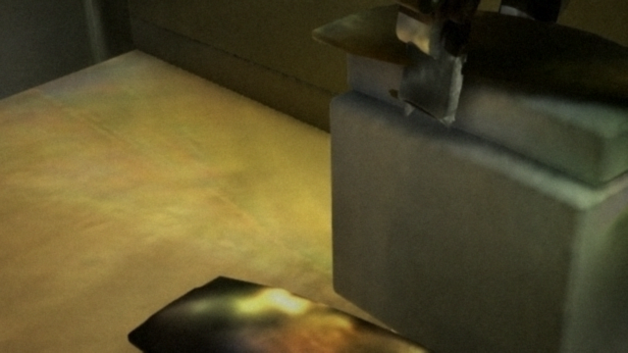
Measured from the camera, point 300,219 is 57 centimetres away.
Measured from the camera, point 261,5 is 71 centimetres away.
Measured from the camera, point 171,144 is 69 centimetres away.
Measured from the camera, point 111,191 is 61 centimetres away.
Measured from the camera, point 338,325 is 24 centimetres away.
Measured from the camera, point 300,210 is 58 centimetres away.
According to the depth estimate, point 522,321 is 29 centimetres from the camera.
